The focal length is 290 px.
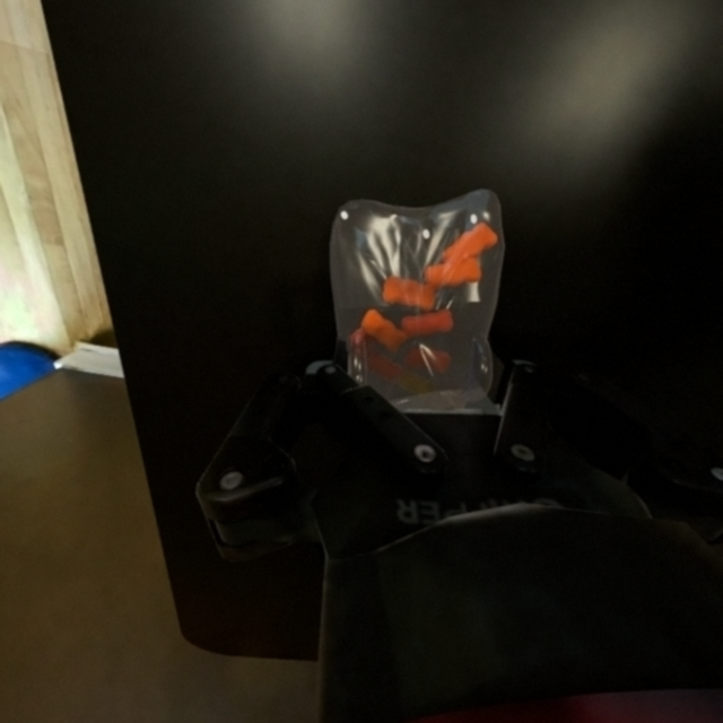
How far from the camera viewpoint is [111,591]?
1.503 ft

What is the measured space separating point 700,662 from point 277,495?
0.070m

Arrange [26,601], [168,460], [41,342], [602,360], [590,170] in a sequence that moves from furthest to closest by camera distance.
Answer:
[41,342], [26,601], [168,460], [602,360], [590,170]

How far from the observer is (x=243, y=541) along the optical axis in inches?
2.92

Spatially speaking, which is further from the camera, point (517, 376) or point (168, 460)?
point (168, 460)

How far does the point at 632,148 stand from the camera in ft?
0.445

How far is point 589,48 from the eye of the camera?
11.9 centimetres

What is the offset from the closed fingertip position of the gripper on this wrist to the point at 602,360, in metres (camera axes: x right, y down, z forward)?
(0.133, 0.010, 0.020)

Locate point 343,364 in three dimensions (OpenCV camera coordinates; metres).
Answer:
(-0.008, 0.001, 0.128)

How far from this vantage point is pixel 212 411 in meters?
0.208

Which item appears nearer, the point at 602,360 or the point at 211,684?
the point at 602,360

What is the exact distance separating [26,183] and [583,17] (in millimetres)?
1167

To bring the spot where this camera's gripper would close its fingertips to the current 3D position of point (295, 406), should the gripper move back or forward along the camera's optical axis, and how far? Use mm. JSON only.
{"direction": "back", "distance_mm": 57}

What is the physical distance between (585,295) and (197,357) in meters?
0.243

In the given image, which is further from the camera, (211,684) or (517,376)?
(211,684)

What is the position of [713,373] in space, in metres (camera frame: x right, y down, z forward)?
(0.242, 0.008, 0.197)

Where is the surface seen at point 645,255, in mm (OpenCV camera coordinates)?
(158, -59, 159)

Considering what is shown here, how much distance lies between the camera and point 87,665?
388 mm

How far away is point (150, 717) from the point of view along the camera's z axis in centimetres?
36.4

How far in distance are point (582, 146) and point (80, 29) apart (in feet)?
0.723

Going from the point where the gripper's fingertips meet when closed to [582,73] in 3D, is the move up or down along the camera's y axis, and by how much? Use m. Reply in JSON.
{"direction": "up", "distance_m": 0.114}

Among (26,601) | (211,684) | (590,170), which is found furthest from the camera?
(26,601)

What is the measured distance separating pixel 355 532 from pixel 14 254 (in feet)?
4.195

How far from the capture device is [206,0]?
112mm

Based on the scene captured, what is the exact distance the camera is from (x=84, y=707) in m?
0.359

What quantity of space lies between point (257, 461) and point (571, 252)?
18.7 cm

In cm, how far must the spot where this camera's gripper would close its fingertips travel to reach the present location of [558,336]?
9.8
